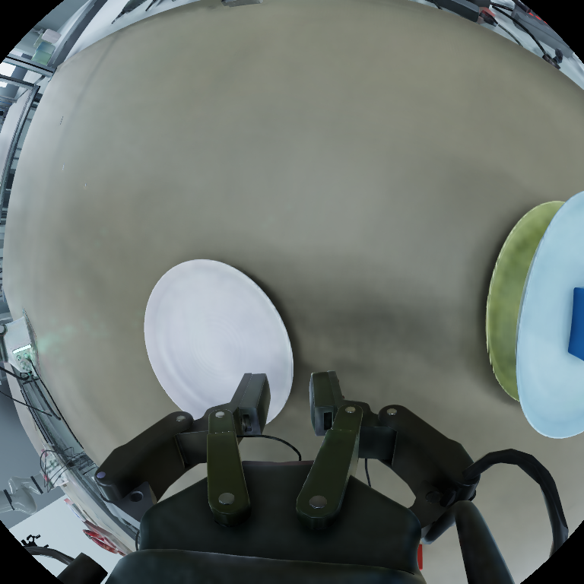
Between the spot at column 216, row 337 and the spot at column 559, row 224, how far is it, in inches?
12.5
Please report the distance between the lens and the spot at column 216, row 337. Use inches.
10.1
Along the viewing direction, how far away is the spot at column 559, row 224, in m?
0.101
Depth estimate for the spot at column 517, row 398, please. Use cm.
14.9
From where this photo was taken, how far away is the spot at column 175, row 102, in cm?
25.0
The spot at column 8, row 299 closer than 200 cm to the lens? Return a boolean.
True
